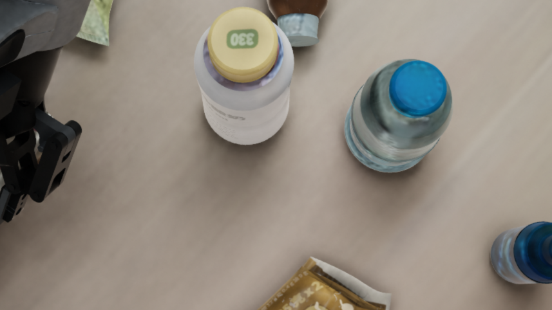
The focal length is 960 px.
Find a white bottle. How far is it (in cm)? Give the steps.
Position in the image: (234, 101)
Edge pixels: (199, 87), (291, 81)
Size in pixels = √((291 − 199)² + (87 − 81)²) = 92 px
Actual size ≈ 5.9 cm
Distance = focal length × actual size / size in pixels = 960 × 5.9 / 92 = 61.6 cm
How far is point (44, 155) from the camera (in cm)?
62.9
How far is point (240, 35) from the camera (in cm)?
57.1
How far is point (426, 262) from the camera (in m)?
0.739
